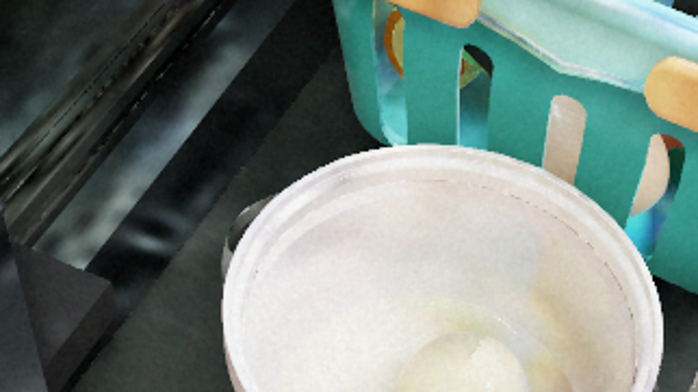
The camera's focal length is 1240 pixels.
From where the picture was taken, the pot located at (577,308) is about 14.9 inches away.
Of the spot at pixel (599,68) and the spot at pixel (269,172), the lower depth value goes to the spot at pixel (599,68).
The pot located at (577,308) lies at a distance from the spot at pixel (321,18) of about 7.2 inches.
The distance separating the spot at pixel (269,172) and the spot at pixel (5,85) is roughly 4.2 inches.
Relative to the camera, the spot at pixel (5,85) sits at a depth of 18.5 inches.
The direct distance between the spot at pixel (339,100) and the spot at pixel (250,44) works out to 1.9 inches.
